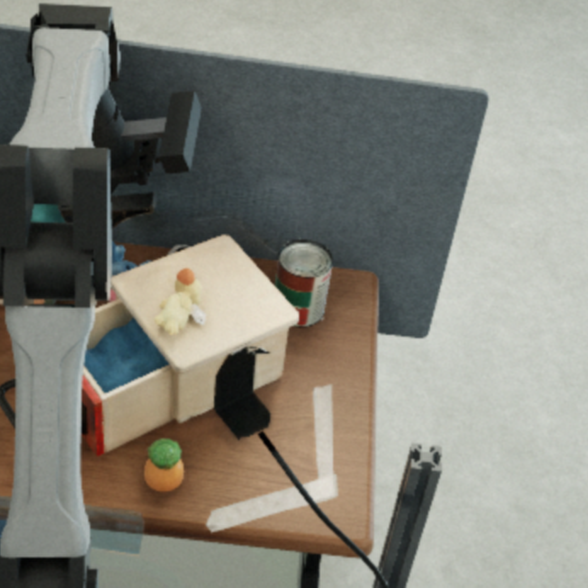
How long is the orange toy pineapple please?
Estimated 5.1 centimeters.
Give me the width of the orange toy pineapple, please.
3.6 centimeters wide.
